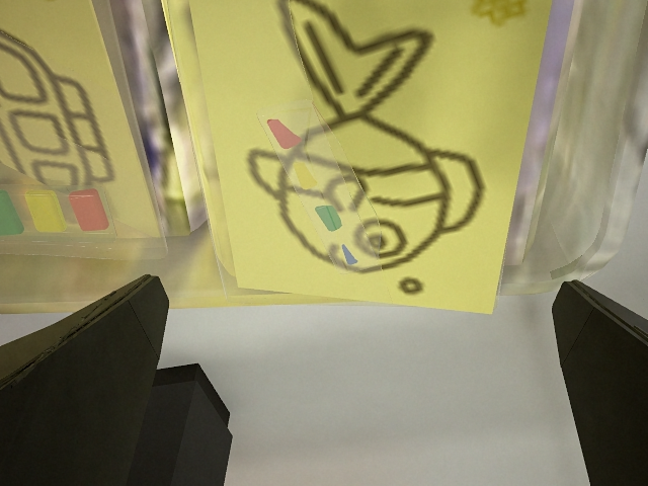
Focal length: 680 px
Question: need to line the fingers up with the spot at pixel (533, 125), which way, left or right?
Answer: right

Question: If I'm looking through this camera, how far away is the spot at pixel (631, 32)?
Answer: ~6.7 in

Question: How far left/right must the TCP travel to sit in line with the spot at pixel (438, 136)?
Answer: right by 0.8 in

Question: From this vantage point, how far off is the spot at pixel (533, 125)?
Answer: ~7.5 in

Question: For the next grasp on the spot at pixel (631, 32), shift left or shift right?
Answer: right

